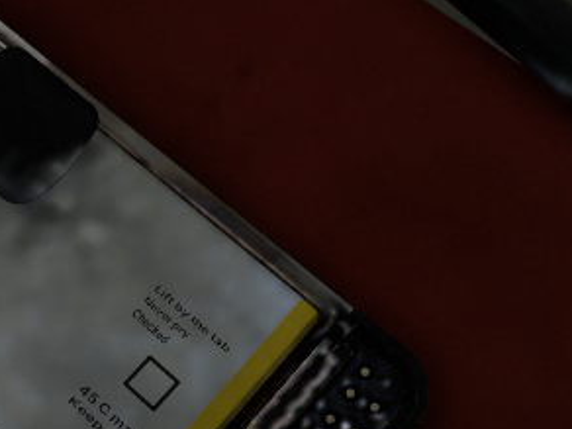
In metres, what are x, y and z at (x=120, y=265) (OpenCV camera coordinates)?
(-0.022, 0.007, 0.128)

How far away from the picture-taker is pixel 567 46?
5.48 inches

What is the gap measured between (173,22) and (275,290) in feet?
0.166

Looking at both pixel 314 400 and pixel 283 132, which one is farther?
pixel 283 132

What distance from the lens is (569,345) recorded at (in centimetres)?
13.3

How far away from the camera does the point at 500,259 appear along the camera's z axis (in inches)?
5.42

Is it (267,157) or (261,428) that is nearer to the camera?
(261,428)

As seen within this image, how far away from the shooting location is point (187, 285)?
127 millimetres

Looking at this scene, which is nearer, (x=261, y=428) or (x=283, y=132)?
(x=261, y=428)

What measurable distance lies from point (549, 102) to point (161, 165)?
2.37 inches

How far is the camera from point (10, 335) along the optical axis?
0.124 metres

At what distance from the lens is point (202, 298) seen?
0.415 ft

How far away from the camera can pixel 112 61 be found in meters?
0.149

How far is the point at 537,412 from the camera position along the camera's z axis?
0.130 metres

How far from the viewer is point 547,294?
13.6cm

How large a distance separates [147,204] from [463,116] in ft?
0.165

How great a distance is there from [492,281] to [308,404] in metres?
0.033

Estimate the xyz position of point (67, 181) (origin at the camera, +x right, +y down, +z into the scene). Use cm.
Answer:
(-3.0, -0.5, 13.2)

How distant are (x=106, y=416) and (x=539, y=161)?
0.240ft

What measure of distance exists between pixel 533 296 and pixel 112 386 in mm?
60

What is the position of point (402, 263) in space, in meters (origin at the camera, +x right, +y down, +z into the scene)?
(0.017, 0.007, 0.137)
